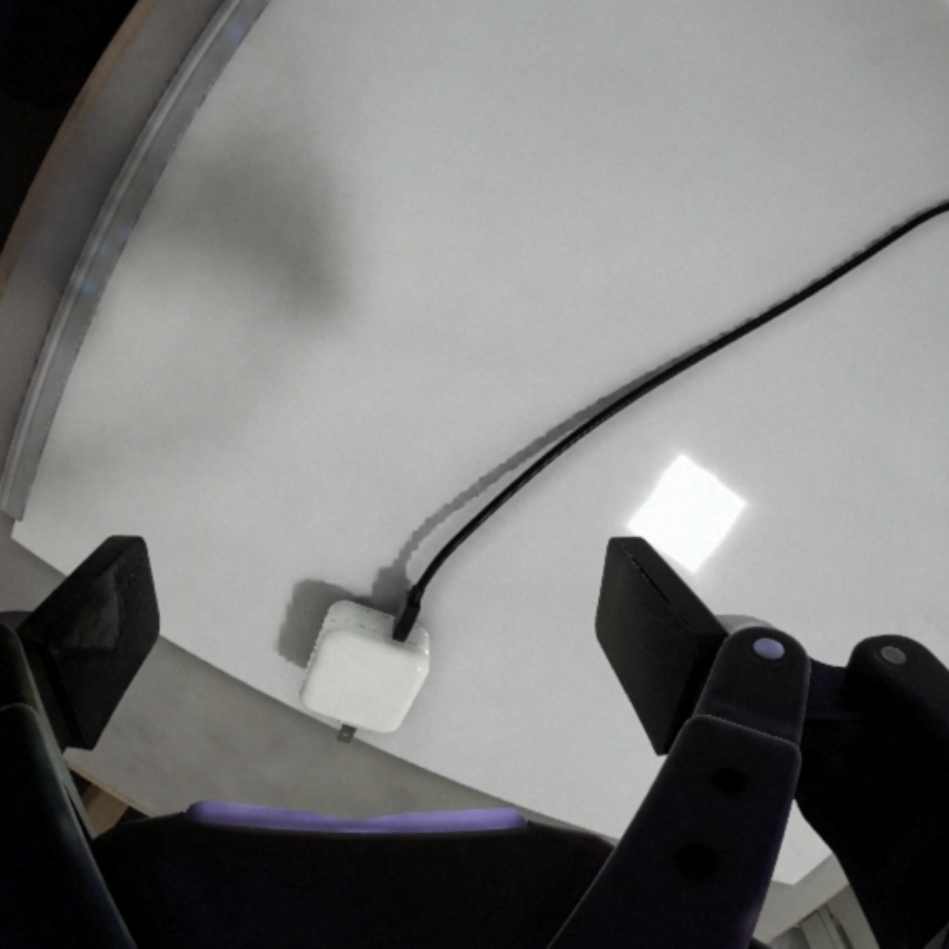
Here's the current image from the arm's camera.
Input: How far the fingers are from the white power adapter at (338,670)?
Output: 12.0 centimetres
Input: How far the fingers are from the black cable at (889,238)?
Output: 25.8 centimetres
Input: How far the fingers are from the point at (4,452)?
Output: 22.3 centimetres
Input: How far the fingers are from the point at (569,225)?
Output: 14.6 centimetres
Input: How far the fingers are from the point at (253,672)?
Output: 16.8 centimetres
